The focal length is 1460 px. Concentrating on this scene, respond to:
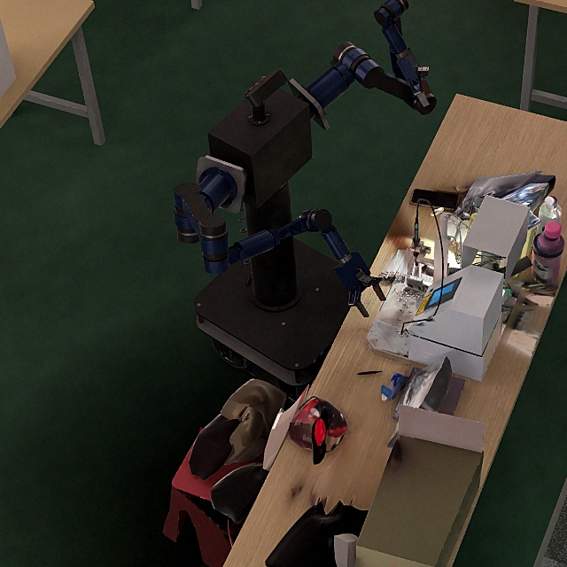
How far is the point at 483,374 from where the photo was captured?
453.0cm

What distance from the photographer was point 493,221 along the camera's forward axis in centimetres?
441.7

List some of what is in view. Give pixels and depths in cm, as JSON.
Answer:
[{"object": "white machine", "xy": [457, 332], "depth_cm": 438.6}, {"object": "cardboard box", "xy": [424, 444], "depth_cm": 416.4}, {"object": "brown bag", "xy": [260, 420], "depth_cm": 460.9}]

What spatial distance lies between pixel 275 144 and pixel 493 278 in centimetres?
80.7

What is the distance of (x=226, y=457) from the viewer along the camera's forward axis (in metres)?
4.570

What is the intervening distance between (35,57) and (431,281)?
6.149 ft

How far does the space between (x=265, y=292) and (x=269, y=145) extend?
76.2 centimetres

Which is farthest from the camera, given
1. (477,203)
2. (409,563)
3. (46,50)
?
(46,50)

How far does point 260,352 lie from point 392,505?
1.196m

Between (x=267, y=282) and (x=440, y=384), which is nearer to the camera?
(x=440, y=384)

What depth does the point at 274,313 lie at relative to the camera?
5.217m

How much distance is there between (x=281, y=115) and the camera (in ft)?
15.141

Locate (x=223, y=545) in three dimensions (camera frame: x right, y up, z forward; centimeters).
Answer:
(-19.6, -86.0, 479.9)

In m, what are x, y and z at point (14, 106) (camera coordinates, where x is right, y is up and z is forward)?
(-1.006, 0.661, 5.467)

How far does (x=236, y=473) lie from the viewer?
4.539 meters

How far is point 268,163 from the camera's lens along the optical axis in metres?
4.613

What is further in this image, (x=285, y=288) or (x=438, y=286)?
(x=285, y=288)

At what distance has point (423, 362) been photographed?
4.571 meters
